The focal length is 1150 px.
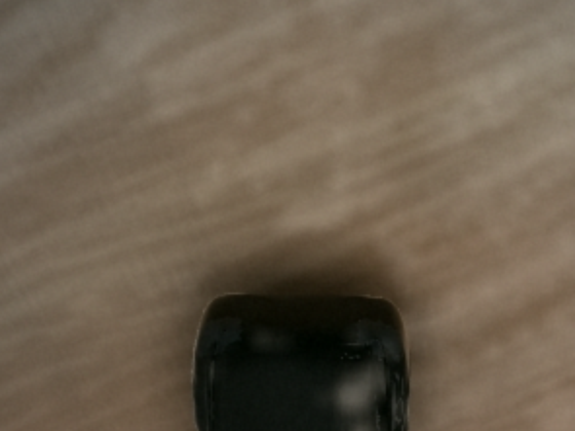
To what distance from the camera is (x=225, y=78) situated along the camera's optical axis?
0.434ft

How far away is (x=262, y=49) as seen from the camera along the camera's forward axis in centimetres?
13.0

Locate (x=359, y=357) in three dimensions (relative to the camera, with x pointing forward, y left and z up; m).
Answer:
(0.138, -0.009, -0.017)

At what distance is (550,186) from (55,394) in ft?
0.246

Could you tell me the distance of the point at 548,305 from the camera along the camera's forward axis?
0.485 feet

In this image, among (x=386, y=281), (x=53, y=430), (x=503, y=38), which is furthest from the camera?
(x=53, y=430)

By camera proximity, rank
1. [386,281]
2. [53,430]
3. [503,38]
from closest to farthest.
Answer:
1. [503,38]
2. [386,281]
3. [53,430]

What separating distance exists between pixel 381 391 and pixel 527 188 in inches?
1.20

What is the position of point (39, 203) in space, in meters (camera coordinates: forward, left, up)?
(0.145, 0.031, 0.001)

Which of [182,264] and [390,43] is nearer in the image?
[390,43]

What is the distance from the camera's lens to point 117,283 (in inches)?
5.95

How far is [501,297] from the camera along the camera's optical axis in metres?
0.148

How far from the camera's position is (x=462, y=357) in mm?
154

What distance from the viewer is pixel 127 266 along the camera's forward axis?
149mm

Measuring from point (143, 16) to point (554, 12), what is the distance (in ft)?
0.148

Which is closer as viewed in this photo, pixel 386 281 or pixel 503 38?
pixel 503 38

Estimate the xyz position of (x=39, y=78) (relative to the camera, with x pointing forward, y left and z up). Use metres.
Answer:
(0.134, 0.028, 0.016)

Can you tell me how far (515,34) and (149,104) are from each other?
1.69 inches

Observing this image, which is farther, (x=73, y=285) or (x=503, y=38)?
(x=73, y=285)

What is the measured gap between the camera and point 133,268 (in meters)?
0.149

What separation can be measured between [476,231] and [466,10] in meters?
0.030

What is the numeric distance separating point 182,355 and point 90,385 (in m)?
0.015

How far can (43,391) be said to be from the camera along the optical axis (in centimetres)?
16.3
